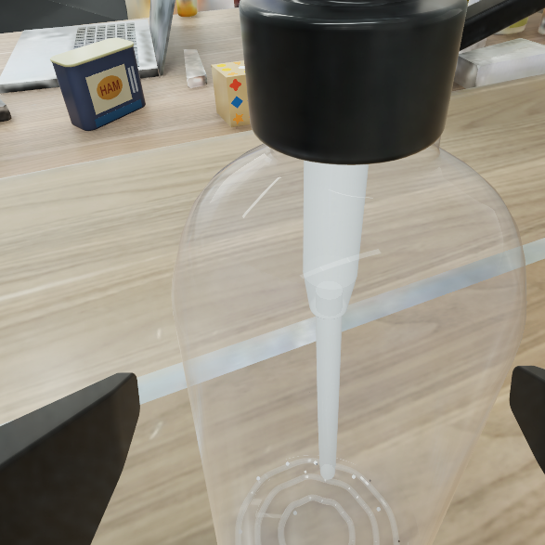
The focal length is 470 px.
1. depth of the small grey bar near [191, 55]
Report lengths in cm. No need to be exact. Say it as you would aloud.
seventy-six centimetres
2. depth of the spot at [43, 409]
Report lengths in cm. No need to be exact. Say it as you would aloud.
eight centimetres
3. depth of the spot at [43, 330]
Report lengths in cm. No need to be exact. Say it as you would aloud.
twenty-six centimetres
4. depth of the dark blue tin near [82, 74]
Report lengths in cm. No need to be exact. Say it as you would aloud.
fifty-four centimetres
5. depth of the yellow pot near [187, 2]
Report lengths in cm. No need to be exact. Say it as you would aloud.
one hundred three centimetres
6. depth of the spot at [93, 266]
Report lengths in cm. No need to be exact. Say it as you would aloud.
thirty centimetres
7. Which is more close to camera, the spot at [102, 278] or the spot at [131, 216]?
the spot at [102, 278]
